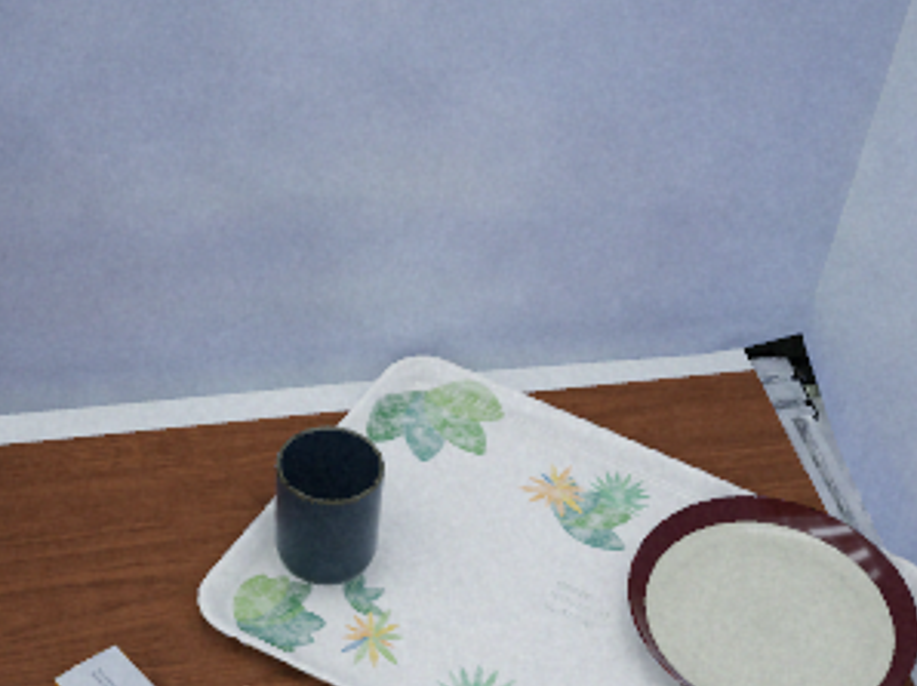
Question: Estimate the dark cup at <306, 530>'s real width, not how big it looks in the image.
A) 68 millimetres
B) 124 millimetres
C) 38 millimetres
Answer: A

Question: Give the true size of the dark cup at <306, 530> along its longest axis.
A) 106 millimetres
B) 173 millimetres
Answer: A

Question: Measure the straight-line distance from the beige plate at <789, 647> to the dark cup at <306, 530>.
A) 70 millimetres
B) 154 millimetres
C) 32 millimetres
D) 336 millimetres
Answer: D

